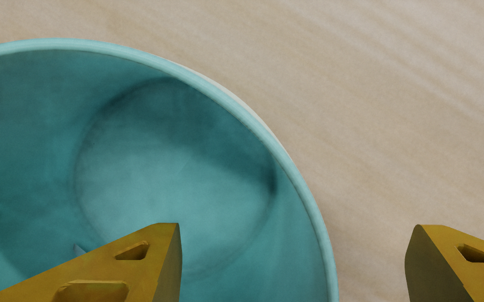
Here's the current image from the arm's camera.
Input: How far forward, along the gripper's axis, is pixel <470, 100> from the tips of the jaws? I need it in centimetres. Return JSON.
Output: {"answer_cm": 7.5}
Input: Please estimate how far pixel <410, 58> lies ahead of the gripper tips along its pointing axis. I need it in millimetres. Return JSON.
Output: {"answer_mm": 84}
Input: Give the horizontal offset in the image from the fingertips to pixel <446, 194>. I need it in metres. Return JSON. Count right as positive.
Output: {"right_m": 0.059}
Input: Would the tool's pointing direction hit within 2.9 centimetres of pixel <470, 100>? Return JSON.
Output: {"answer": false}
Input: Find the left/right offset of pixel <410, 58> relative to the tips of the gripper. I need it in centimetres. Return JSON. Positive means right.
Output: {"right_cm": 4.5}
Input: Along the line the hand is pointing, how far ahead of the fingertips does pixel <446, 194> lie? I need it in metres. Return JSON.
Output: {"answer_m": 0.058}
